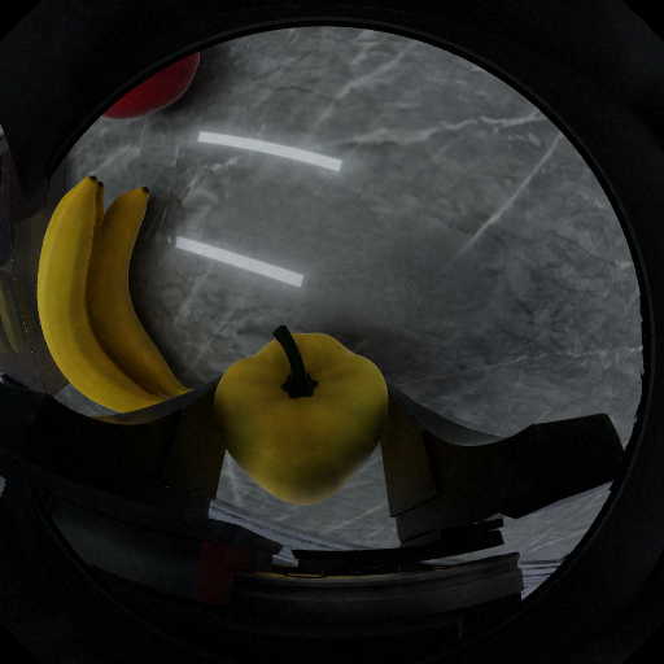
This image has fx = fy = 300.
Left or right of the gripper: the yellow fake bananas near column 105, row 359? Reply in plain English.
The answer is left.
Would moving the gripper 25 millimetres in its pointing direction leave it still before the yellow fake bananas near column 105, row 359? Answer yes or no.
no
